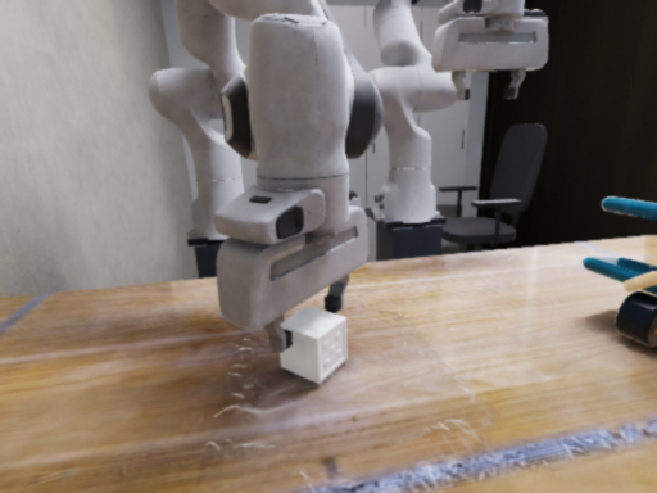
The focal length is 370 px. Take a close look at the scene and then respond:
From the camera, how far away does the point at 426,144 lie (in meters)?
0.95

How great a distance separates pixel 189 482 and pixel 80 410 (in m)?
0.16

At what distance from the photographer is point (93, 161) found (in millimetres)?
1369

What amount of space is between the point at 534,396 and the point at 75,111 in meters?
1.53

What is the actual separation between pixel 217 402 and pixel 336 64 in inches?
12.95

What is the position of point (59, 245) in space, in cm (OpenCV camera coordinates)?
(-79.0, -0.2, 109.5)

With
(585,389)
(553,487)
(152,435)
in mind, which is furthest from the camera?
(585,389)

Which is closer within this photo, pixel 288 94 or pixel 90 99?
pixel 288 94

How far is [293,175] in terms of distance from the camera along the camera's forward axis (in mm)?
312

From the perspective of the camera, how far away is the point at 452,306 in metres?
0.55

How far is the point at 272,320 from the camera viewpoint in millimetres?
327

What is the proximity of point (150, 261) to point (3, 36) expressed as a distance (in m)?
1.12

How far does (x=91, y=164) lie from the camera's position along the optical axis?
4.446 feet

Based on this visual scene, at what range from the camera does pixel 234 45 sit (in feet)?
2.54

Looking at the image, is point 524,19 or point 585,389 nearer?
point 585,389

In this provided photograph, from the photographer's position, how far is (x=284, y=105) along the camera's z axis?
0.29m

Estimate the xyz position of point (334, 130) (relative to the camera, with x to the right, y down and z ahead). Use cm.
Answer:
(0.5, -9.8, 31.4)
